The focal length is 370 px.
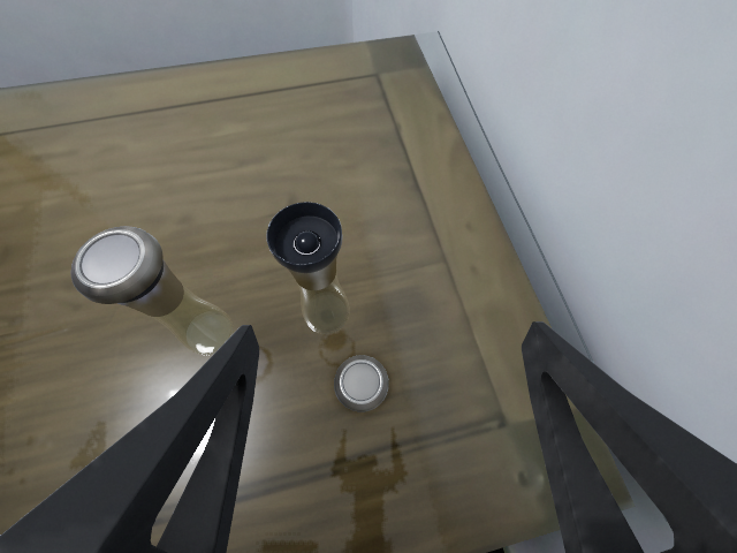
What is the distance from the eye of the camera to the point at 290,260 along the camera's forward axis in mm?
295

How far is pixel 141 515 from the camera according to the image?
0.064 metres

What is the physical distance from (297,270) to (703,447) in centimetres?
24.7

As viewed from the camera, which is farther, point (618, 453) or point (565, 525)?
point (565, 525)

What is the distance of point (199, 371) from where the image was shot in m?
0.094

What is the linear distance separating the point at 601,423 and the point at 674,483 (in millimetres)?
19

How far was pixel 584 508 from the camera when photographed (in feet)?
0.313

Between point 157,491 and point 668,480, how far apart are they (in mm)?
93

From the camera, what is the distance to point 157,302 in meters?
0.306

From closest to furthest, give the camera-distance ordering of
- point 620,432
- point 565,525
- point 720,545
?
point 720,545 → point 620,432 → point 565,525

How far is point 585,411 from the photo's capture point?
88 millimetres

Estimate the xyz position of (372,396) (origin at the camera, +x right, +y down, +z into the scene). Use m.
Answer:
(0.005, 0.135, 0.409)

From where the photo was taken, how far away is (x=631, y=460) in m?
0.074

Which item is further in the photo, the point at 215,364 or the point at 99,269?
the point at 99,269

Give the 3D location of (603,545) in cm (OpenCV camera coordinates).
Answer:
(5.9, 6.8, 9.2)

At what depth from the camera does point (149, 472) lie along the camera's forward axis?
0.067m
